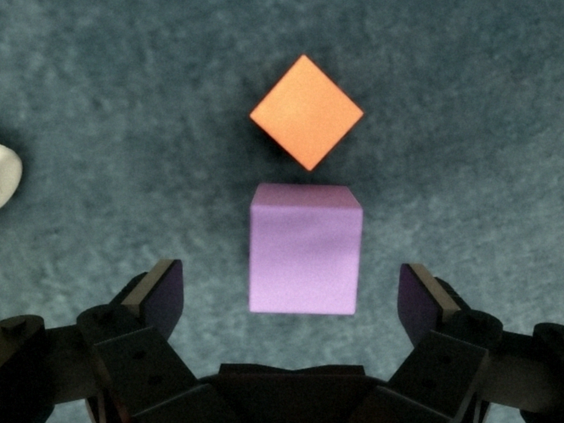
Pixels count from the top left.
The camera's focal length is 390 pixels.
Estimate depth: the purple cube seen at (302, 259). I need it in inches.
Roughly 7.0 in
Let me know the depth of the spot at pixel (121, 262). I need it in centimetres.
Roughly 23.4 cm
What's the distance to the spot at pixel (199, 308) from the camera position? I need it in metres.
Roughly 0.241 m
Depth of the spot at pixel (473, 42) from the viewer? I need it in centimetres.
Roughly 19.9 cm
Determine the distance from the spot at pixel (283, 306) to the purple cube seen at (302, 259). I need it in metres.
Roughly 0.025 m
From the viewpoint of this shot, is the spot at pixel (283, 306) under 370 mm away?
Yes
